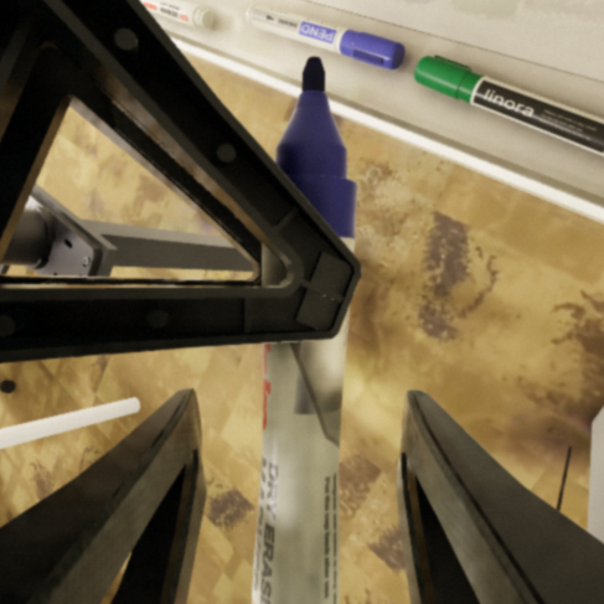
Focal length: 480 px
What is the distance between the camera and the white marker at (x=186, y=10) (centimetres)? Tell me briefly.
=> Close to 38.7 cm.
Determine the distance from the spot at pixel (x=495, y=466) to the spot at pixel (x=22, y=60). In centimetres, please. Tell me briefly.
=> Around 8.5 cm.
What's the range from the camera to the spot at pixel (x=199, y=295) (centimetres)? Tell me briefly.
=> 6.9 cm or so.
Next, the distance between the white marker at (x=186, y=10) and the spot at pixel (x=20, y=318). In centimetres, please. Tell me briefly.
=> 41.1 cm
